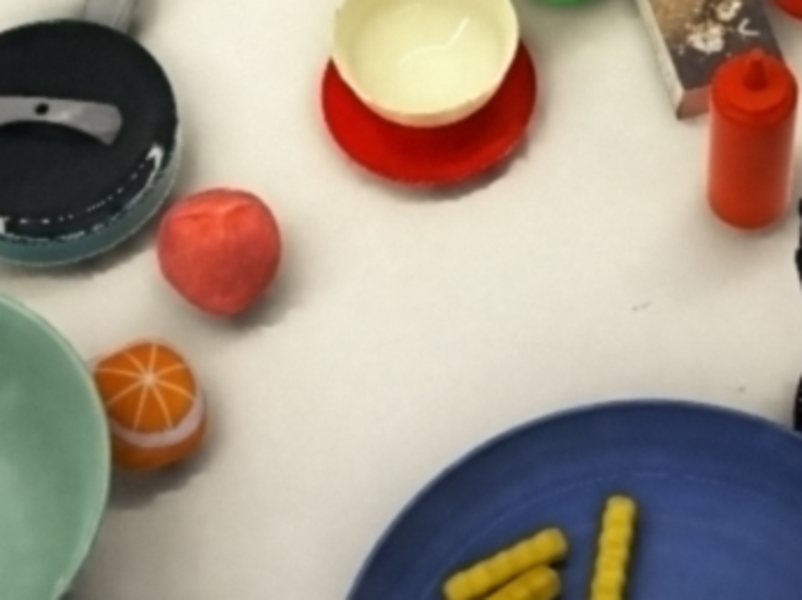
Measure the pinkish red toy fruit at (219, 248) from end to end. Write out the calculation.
True span ≈ 5.2 cm
Edge pixels: (219, 188), (219, 314)
Apparent span = 314 − 188 = 126 px
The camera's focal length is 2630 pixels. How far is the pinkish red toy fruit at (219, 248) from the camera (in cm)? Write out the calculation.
Depth = focal length × true span ÷ apparent span = 2630 × 5.2 ÷ 126 = 108.5 cm
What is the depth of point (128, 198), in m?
1.122
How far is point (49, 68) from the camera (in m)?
1.159
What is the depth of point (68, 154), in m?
1.132
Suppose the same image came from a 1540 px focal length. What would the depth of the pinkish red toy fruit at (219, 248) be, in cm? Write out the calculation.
Depth = focal length × true span ÷ apparent span = 1540 × 5.2 ÷ 126 = 63.6 cm
